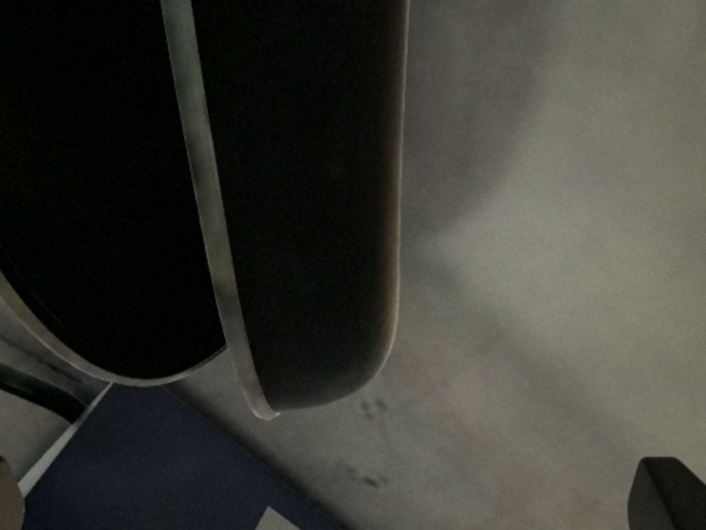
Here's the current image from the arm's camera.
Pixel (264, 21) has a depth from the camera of 123mm.
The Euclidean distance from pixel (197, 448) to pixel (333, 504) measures 49mm.
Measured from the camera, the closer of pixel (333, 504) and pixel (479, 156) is pixel (479, 156).
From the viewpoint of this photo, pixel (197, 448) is 289mm away.
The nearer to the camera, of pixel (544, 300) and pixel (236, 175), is pixel (236, 175).
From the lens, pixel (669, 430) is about 219mm away.
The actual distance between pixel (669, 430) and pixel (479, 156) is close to 82mm.
